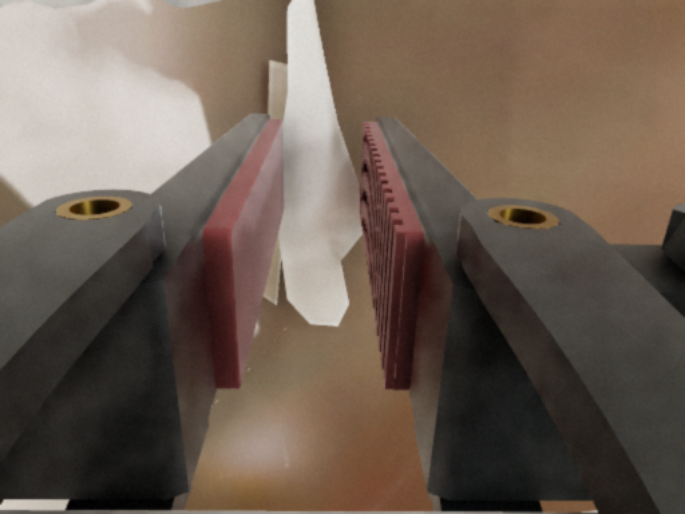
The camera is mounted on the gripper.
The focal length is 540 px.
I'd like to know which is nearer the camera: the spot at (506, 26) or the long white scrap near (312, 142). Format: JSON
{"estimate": "long white scrap near (312, 142)"}
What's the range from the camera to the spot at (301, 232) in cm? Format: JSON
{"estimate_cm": 13.0}
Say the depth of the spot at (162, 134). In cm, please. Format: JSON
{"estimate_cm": 15.7}
